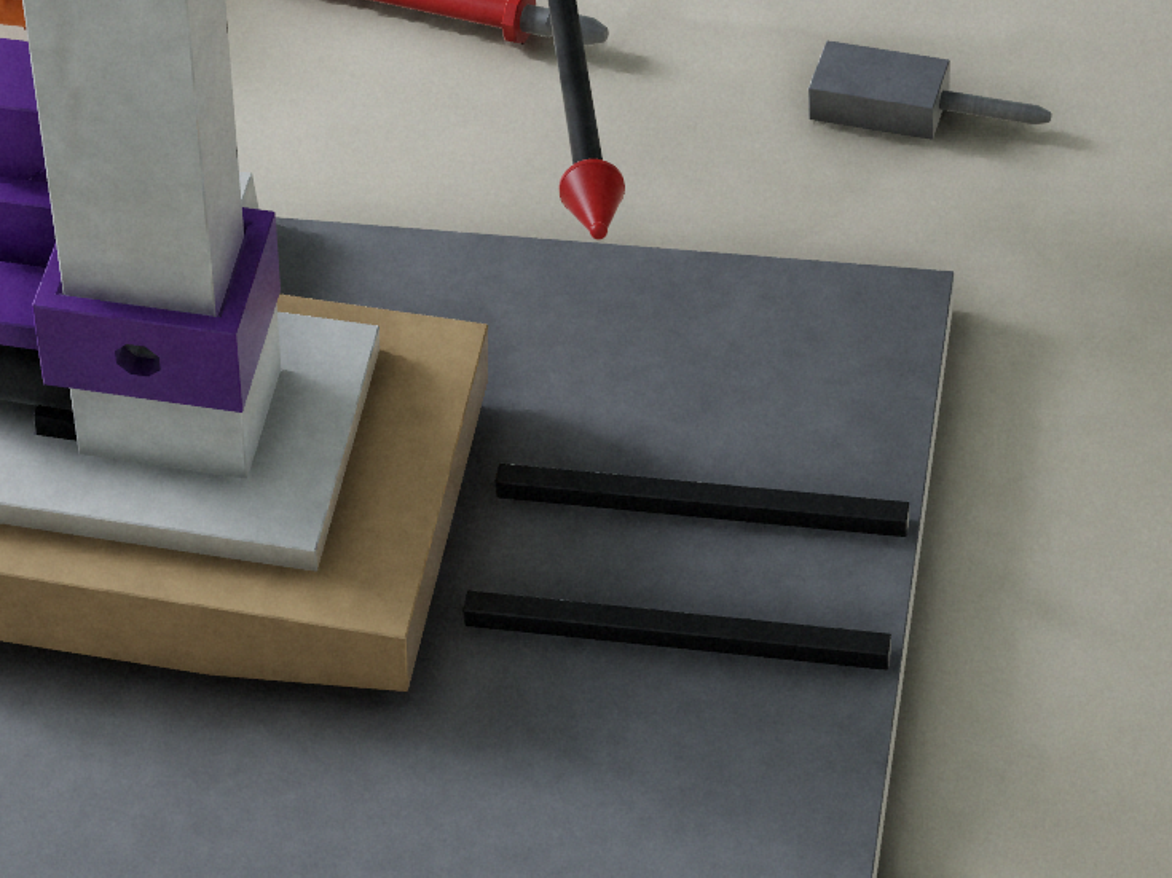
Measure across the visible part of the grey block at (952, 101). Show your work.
Actual span ≈ 4.8 cm
Opposite edges: (811, 78), (1050, 118)
Span in pixels = sqrt((1050 - 811)^2 + (118 - 78)^2) = 242 px
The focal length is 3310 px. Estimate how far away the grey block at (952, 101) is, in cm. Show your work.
Depth = focal length * actual span / span in pixels = 3310 * 4.8 / 242 = 65.7 cm
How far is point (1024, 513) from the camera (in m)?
0.599
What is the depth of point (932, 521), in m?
0.600
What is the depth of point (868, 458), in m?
0.598
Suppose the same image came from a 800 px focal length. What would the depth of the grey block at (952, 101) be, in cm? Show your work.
Depth = focal length * actual span / span in pixels = 800 * 4.8 / 242 = 15.9 cm
